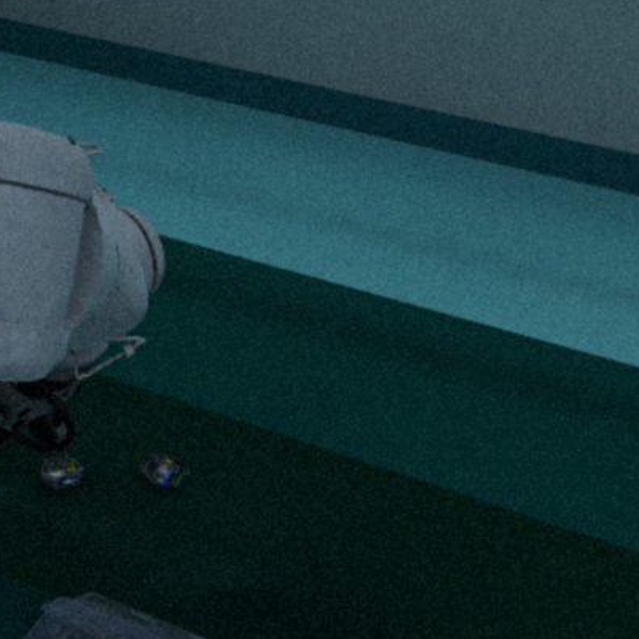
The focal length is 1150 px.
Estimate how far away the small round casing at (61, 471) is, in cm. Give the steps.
True size ~ 4.0 cm
Edges: (41, 475), (84, 468)
Apparent size = sqrt((84 - 41)**2 + (475 - 468)**2) = 44 px
Distance from the camera = focal length * true size / apparent size = 1150 * 4.0 / 44 = 104.5 cm
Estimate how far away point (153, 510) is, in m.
1.040
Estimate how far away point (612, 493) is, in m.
1.097
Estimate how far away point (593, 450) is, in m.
1.154
